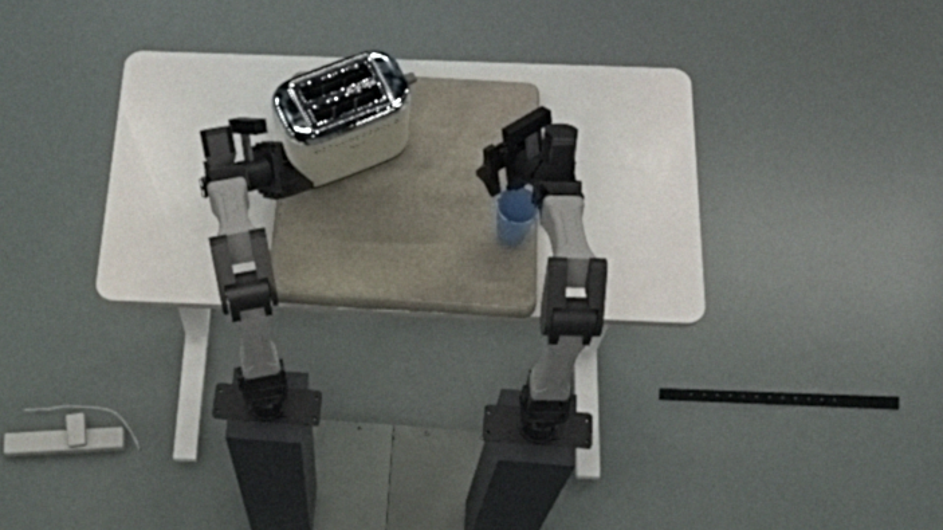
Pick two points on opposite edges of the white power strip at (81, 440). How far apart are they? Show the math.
Real span: about 30.1 cm
Endpoints: (4, 445), (124, 438)
Span in pixels = sqrt((124 - 4)^2 + (445 - 438)^2) = 120 px
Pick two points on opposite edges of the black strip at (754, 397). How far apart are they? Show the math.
Real span: about 60.3 cm
Endpoints: (658, 394), (899, 403)
Span in pixels = sqrt((899 - 658)^2 + (403 - 394)^2) = 241 px
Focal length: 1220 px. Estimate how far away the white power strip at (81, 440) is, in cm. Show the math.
Depth = focal length * real span / span in pixels = 1220 * 30.1 / 120 = 306.0 cm
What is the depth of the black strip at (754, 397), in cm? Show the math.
Depth = focal length * real span / span in pixels = 1220 * 60.3 / 241 = 305.3 cm
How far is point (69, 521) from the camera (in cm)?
301.2
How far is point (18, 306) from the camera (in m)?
3.22
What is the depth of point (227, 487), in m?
3.04
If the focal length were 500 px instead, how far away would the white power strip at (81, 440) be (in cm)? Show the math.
Depth = focal length * real span / span in pixels = 500 * 30.1 / 120 = 125.4 cm
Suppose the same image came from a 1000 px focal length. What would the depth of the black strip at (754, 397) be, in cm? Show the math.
Depth = focal length * real span / span in pixels = 1000 * 60.3 / 241 = 250.2 cm
